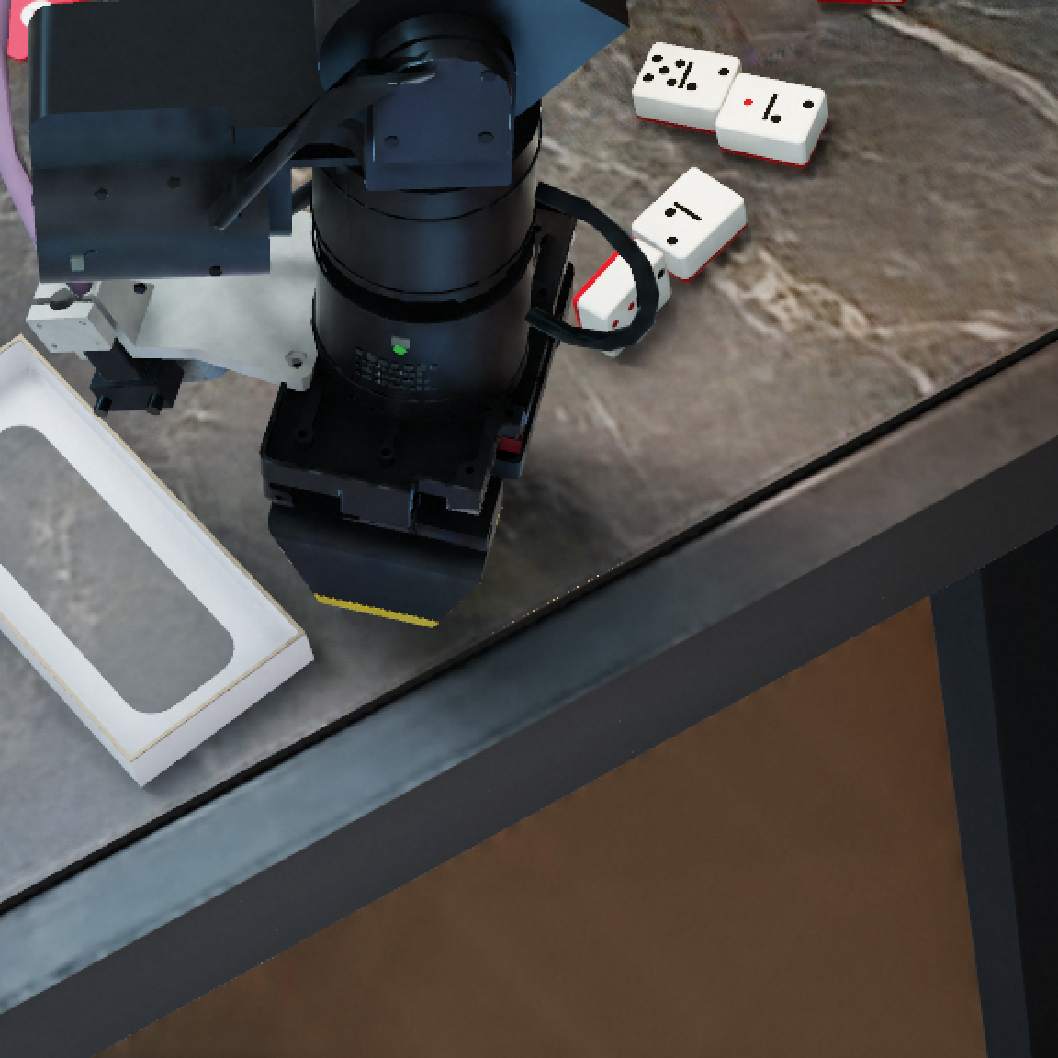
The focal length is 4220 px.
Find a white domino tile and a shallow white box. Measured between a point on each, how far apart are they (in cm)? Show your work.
White domino tile: pixel (772, 118), depth ≈ 127.8 cm
Shallow white box: pixel (118, 546), depth ≈ 124.9 cm
Offset across the image ≈ 23.5 cm
Depth offset = 127.8 - 124.9 = 2.9 cm
Total distance = √(offset across the image² + depth offset²) = √(23.5² + 2.9²) = 23.7 cm
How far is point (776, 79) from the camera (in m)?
1.304
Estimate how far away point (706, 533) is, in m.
1.214
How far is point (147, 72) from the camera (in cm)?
102.5
